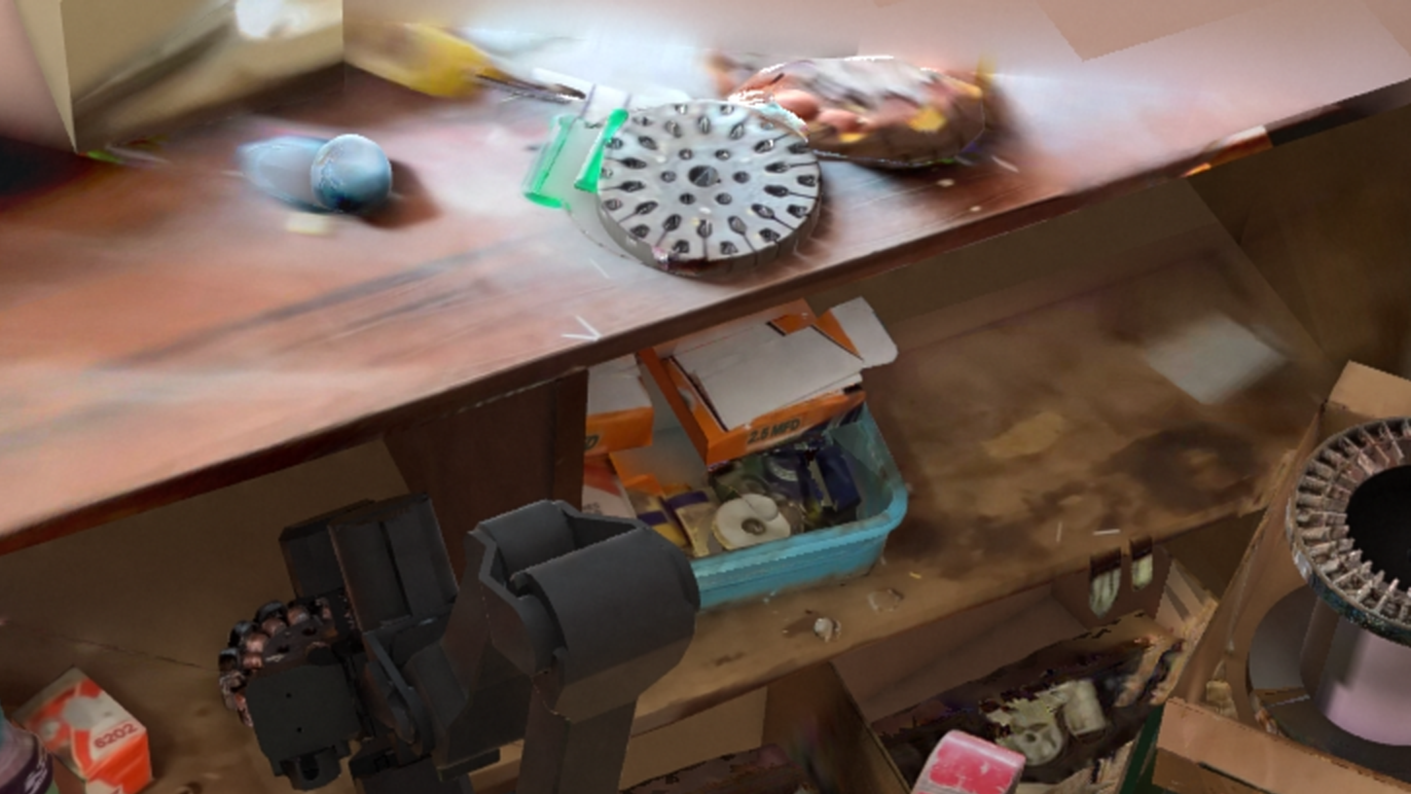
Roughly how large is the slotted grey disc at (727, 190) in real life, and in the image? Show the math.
Actual size ≈ 12.1 cm
Endpoints: (599, 175), (820, 202)
Size in pixels = sqrt((820 - 599)^2 + (202 - 175)^2) = 223 px
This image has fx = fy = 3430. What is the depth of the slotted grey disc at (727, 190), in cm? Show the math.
Distance = focal length * actual size / size in pixels = 3430 * 12.1 / 223 = 186.1 cm
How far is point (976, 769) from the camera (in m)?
1.72
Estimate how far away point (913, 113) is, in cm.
186.0
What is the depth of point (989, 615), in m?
2.59
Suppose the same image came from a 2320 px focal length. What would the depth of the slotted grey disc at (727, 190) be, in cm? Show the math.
Distance = focal length * actual size / size in pixels = 2320 * 12.1 / 223 = 125.9 cm
